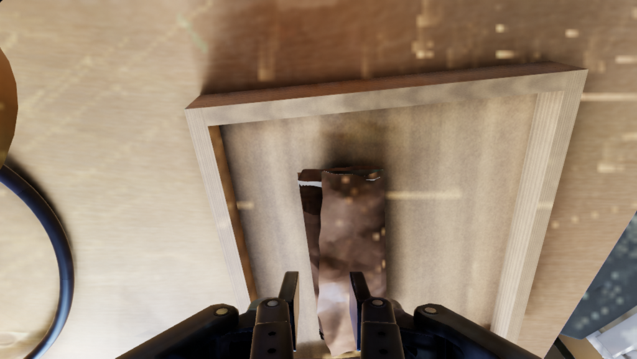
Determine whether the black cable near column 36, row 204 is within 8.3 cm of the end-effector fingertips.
No.

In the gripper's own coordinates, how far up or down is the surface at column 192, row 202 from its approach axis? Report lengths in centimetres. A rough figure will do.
It's 4 cm up.

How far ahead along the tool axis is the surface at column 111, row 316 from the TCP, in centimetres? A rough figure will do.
Still 5 cm.

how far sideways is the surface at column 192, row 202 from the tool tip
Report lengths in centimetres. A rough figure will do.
It's 7 cm to the left.

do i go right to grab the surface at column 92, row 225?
No.

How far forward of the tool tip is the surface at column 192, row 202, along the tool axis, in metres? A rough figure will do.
0.02 m or so.

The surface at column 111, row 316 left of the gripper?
Yes.

